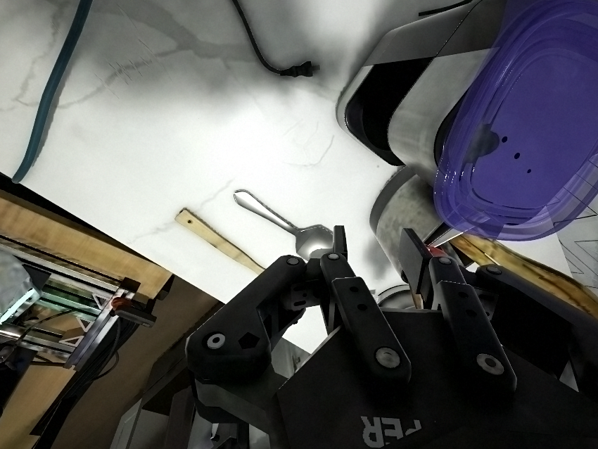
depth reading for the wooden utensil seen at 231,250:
47 cm.
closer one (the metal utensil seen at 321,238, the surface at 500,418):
The surface at 500,418.
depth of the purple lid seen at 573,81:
17 cm.
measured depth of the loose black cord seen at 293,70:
35 cm.
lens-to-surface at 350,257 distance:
54 cm.
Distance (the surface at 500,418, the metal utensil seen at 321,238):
44 cm.
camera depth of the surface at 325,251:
14 cm.
